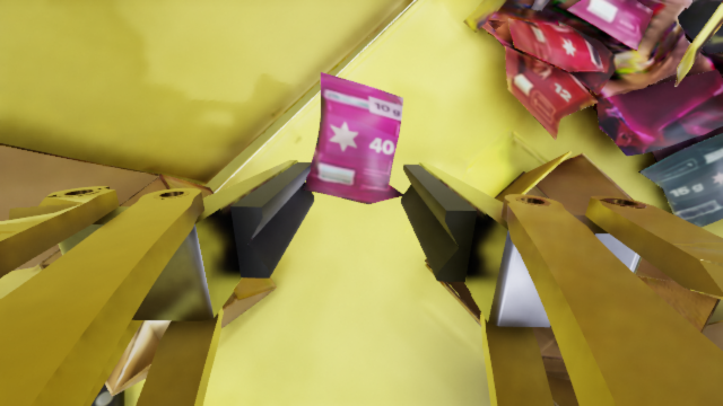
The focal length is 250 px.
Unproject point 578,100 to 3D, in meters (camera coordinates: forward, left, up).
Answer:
(0.178, -0.152, 0.072)

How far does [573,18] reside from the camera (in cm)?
17.6

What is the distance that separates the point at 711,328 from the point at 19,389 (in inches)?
12.85

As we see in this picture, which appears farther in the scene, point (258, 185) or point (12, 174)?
point (12, 174)

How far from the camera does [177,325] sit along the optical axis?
0.176 ft

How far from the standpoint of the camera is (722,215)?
0.18 metres

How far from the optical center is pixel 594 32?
6.88 inches

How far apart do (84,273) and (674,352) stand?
4.9cm

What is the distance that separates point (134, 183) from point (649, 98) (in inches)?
13.77

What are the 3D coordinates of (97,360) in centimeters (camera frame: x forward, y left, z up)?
(1.9, 2.0, -1.2)

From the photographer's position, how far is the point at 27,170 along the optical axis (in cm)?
11.7

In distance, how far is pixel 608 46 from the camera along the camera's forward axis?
0.18 meters

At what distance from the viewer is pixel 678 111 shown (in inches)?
6.69

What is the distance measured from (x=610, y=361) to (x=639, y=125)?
248 mm

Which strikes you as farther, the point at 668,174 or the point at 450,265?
the point at 668,174

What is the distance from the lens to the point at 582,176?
162mm

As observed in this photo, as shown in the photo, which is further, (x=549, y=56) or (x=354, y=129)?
(x=549, y=56)
